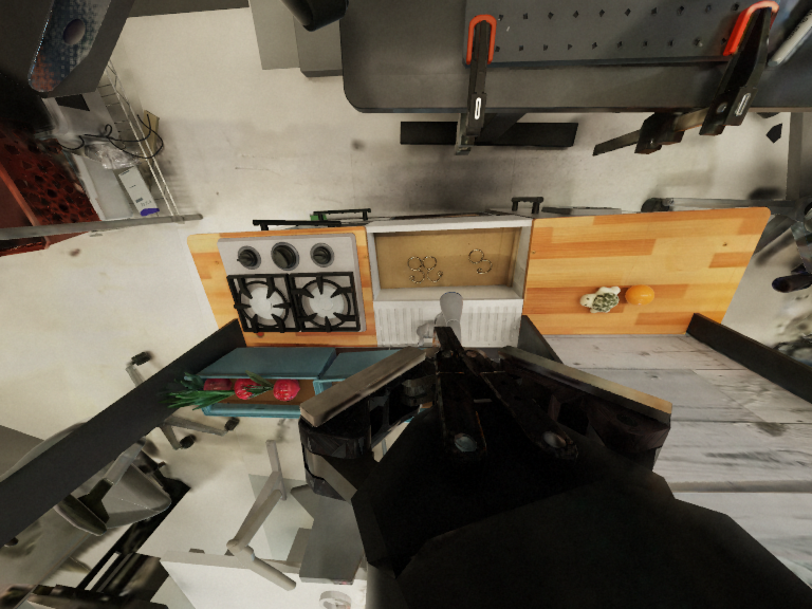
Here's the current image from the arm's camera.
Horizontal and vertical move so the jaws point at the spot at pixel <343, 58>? Left 8.8 cm / up 26.2 cm
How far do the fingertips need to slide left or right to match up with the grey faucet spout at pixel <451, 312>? Right 5.5 cm
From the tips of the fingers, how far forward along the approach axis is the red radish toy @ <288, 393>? 24.0 cm
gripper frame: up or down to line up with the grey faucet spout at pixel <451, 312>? Down
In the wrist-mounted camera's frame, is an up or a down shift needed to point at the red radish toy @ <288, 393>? Down
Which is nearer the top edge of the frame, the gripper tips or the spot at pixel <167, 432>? The gripper tips
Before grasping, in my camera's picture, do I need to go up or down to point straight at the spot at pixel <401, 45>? Up
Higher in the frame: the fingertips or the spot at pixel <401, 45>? The spot at pixel <401, 45>
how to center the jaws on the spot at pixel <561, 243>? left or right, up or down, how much Right 29.3 cm / up 3.7 cm
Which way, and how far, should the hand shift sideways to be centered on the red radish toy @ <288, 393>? Left 22.3 cm
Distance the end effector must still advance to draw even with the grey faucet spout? 20.4 cm
